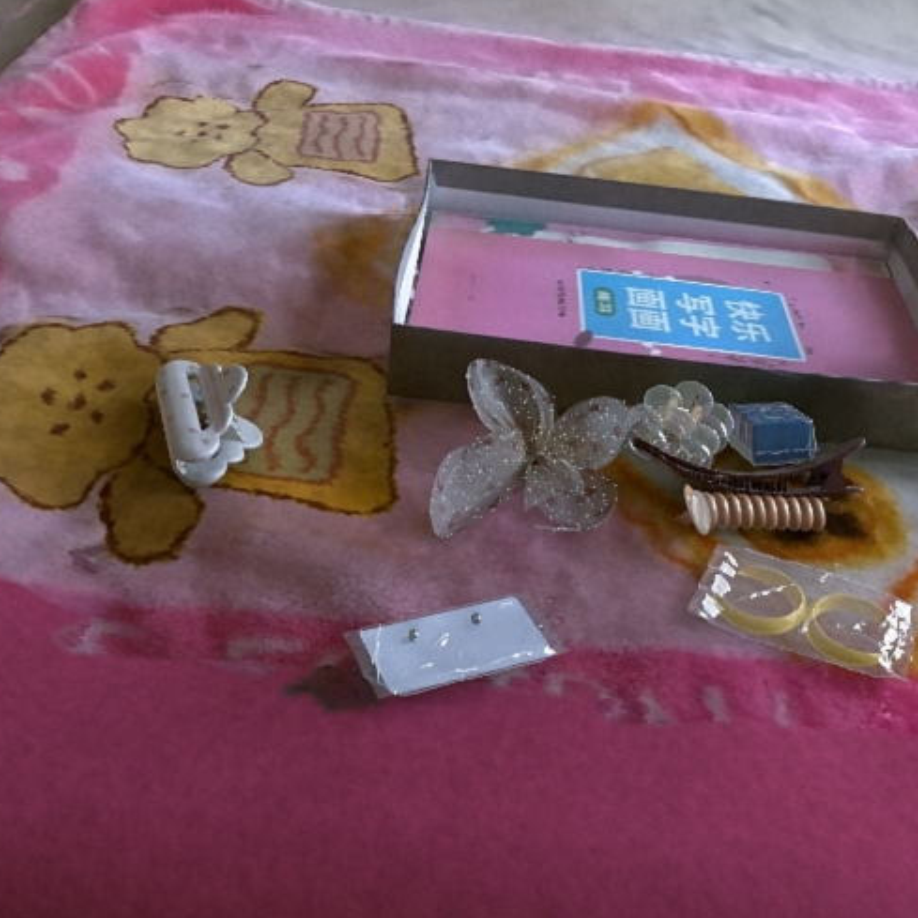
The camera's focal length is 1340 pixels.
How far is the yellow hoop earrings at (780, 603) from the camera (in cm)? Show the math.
Physical size: about 9.2 cm
Endpoints: (700, 579), (913, 643)
Apparent size = sqrt((913 - 700)^2 + (643 - 579)^2) = 222 px
Distance from the camera = focal length * physical size / apparent size = 1340 * 9.2 / 222 = 55.5 cm
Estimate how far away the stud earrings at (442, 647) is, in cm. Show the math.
Physical size: about 7.8 cm
Endpoints: (360, 666), (549, 623)
Apparent size = sqrt((549 - 360)^2 + (666 - 623)^2) = 194 px
Distance from the camera = focal length * physical size / apparent size = 1340 * 7.8 / 194 = 53.9 cm
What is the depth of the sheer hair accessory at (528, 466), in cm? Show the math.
Physical size: about 7.5 cm
Endpoints: (461, 446), (617, 492)
Apparent size = sqrt((617 - 461)^2 + (492 - 446)^2) = 163 px
Distance from the camera = focal length * physical size / apparent size = 1340 * 7.5 / 163 = 61.7 cm
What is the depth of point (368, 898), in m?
0.442
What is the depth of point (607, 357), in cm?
66.9
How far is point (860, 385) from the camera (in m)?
0.676
